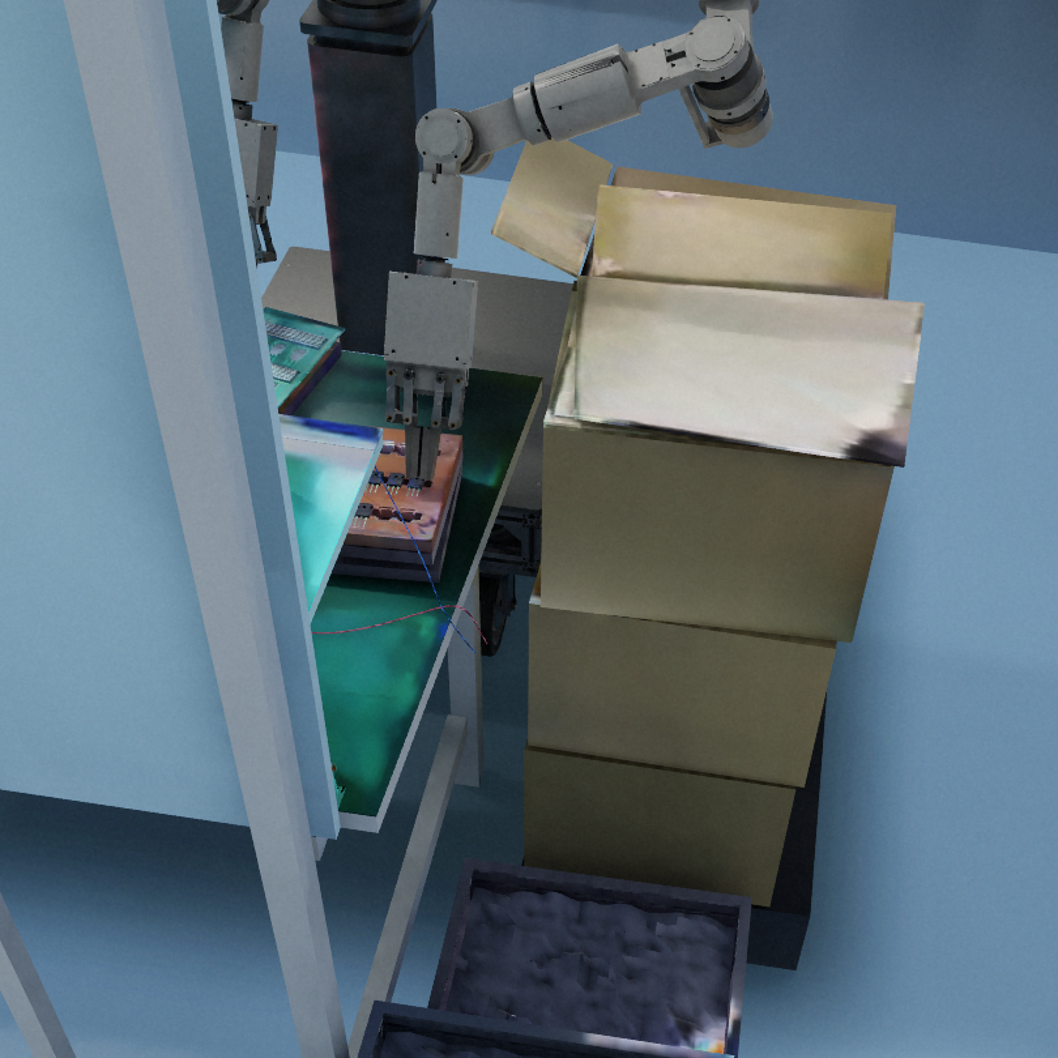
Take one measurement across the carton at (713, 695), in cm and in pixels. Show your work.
Actual span ≈ 36.1 cm
Edges: (529, 653), (819, 720)
Span in the image = √((819 - 529)² + (720 - 653)²) = 298 px
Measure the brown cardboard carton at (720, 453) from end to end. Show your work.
Actual span ≈ 36.3 cm
Edges: (543, 433), (893, 473)
Span in the image = √((893 - 543)² + (473 - 433)²) = 352 px
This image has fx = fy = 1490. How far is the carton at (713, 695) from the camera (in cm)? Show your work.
Distance = focal length × actual span / span in the image = 1490 × 36.1 / 298 = 180.5 cm
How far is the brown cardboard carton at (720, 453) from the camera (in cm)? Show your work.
Distance = focal length × actual span / span in the image = 1490 × 36.3 / 352 = 153.7 cm
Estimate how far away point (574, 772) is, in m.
1.940
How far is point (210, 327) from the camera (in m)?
1.003
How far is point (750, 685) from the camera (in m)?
1.781
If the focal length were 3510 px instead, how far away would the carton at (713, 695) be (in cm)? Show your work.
Distance = focal length × actual span / span in the image = 3510 × 36.1 / 298 = 425.2 cm
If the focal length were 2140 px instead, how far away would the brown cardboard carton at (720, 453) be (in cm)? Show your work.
Distance = focal length × actual span / span in the image = 2140 × 36.3 / 352 = 220.7 cm
